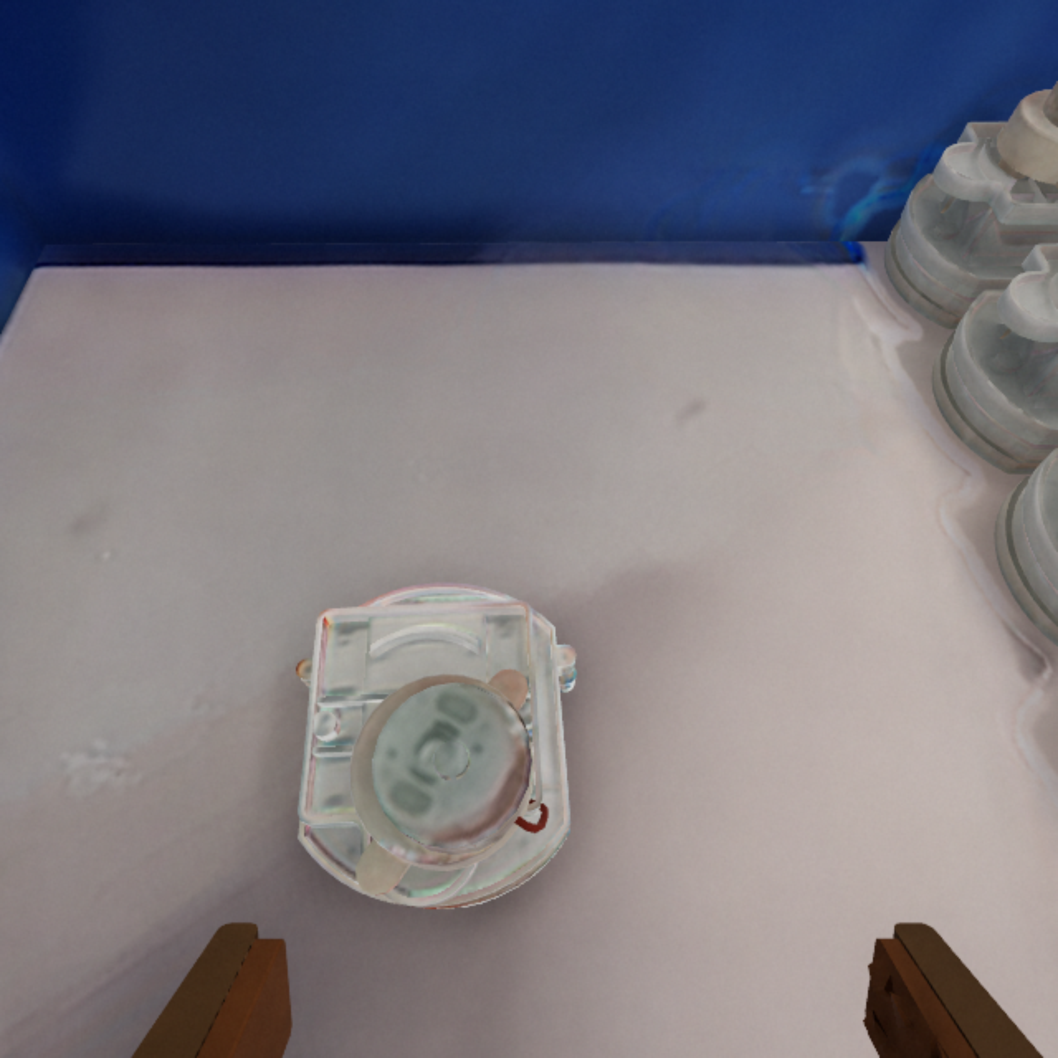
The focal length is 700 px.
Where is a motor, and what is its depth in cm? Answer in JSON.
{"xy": [452, 739], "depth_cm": 11.0}
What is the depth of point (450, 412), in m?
0.239
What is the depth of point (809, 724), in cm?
18.7
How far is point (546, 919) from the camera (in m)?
0.164
